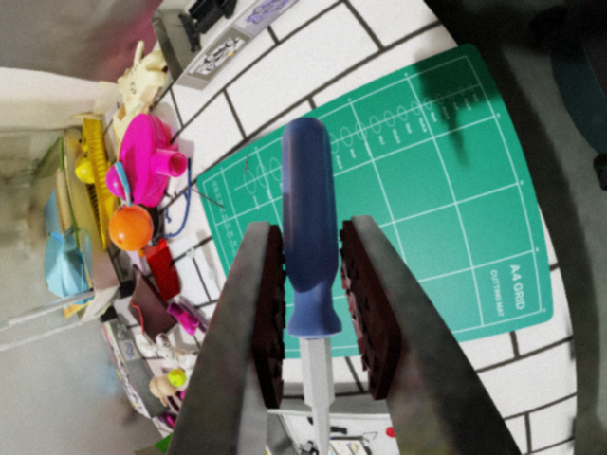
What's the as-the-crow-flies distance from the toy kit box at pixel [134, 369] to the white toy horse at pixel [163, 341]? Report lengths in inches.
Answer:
~9.0 in
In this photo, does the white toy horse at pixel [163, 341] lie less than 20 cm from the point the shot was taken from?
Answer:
no
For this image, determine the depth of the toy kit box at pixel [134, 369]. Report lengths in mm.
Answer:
The depth is 475 mm.
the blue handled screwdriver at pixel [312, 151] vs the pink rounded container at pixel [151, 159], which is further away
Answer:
Probably the pink rounded container.
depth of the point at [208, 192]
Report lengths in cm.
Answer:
Maybe 30.6 cm.
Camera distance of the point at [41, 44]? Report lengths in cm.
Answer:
Looks like 20.1 cm.
